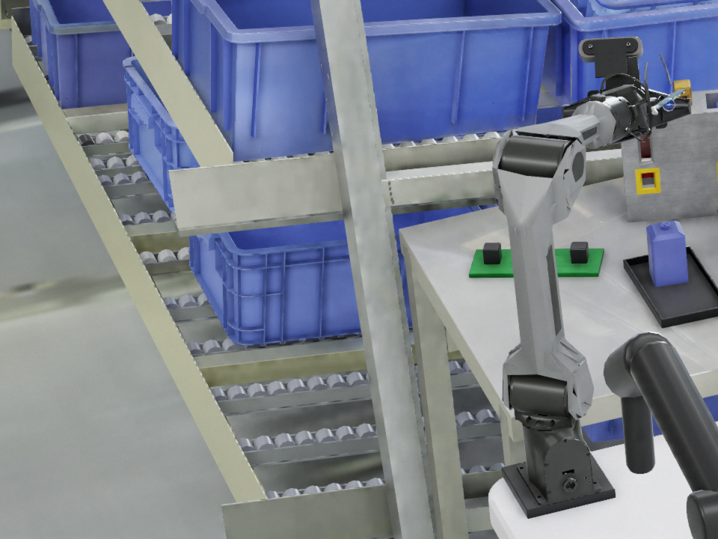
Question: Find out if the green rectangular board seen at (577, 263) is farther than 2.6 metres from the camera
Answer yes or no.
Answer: yes

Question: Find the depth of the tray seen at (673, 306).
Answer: 4.37 metres

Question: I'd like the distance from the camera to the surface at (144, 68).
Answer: 5.08 metres

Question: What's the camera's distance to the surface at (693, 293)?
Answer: 4.40 metres

